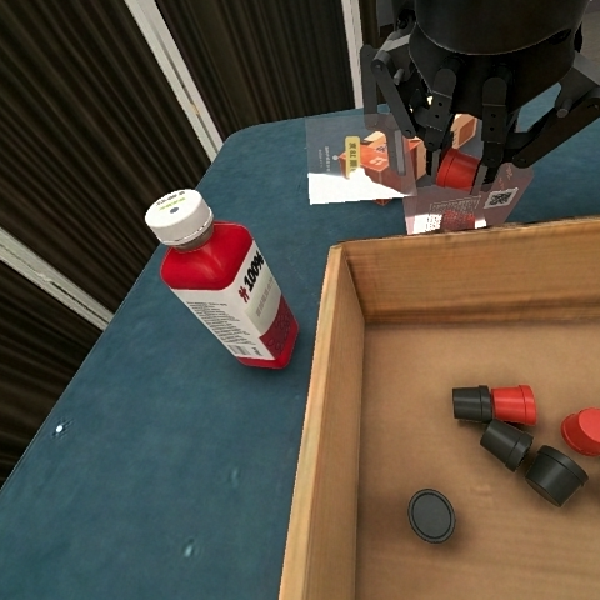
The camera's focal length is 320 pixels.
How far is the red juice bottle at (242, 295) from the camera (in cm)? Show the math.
Real size ≈ 7.2 cm
Edge pixels: (201, 320), (273, 277)
Size in pixels = √((273 - 201)² + (320 - 277)²) = 84 px
Depth = focal length × real size / size in pixels = 320 × 7.2 / 84 = 27.4 cm
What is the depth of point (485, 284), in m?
0.28
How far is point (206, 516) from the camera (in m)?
0.26
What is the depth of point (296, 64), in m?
0.97
